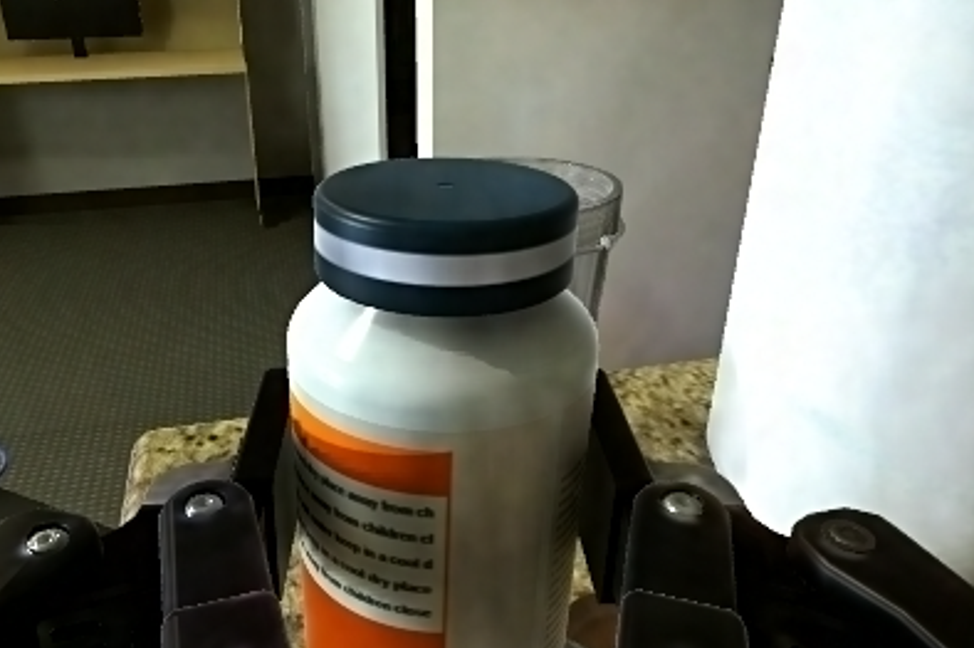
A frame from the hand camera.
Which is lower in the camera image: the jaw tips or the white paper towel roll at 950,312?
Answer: The jaw tips
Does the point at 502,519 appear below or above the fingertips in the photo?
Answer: Below
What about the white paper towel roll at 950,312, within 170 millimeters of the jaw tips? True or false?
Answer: False
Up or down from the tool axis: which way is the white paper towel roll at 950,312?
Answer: Down
